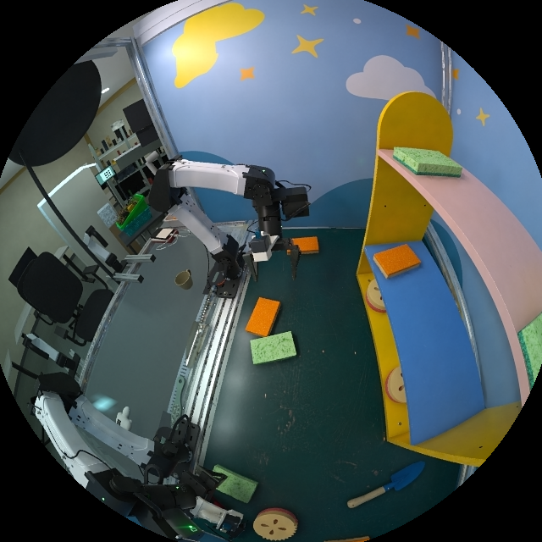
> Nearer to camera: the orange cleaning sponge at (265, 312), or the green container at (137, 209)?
the orange cleaning sponge
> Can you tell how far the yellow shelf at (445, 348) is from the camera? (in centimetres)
27.5 centimetres
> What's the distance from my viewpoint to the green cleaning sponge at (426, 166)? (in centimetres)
19.8 centimetres
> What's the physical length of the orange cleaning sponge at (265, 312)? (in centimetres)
11.5 centimetres
